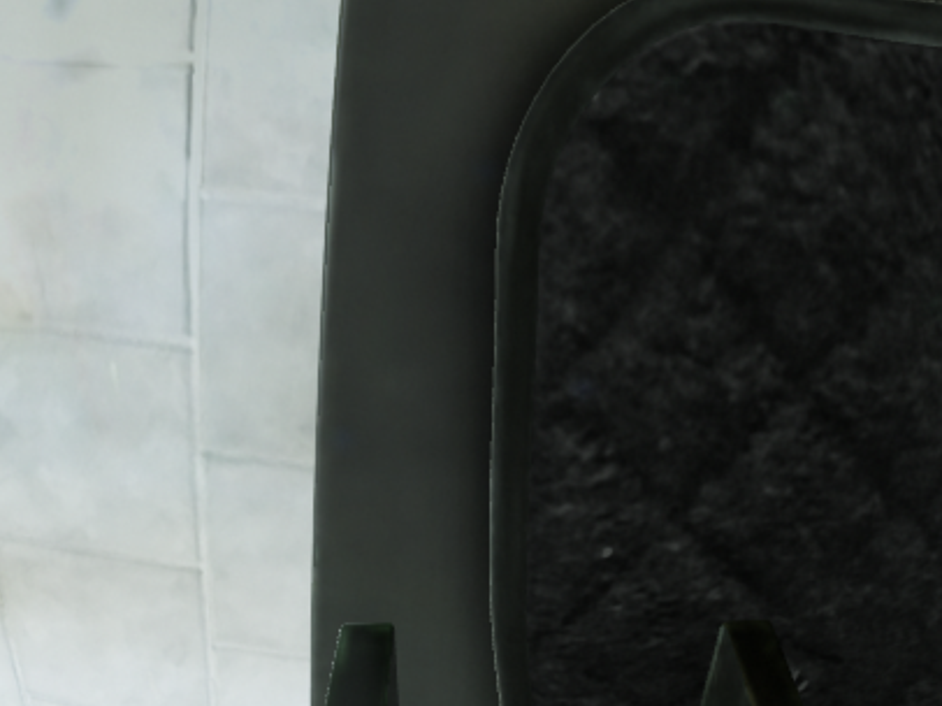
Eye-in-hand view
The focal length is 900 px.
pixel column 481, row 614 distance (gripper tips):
1.6 inches.
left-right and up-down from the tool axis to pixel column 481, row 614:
Left: 0.3 inches; down: 0.8 inches.
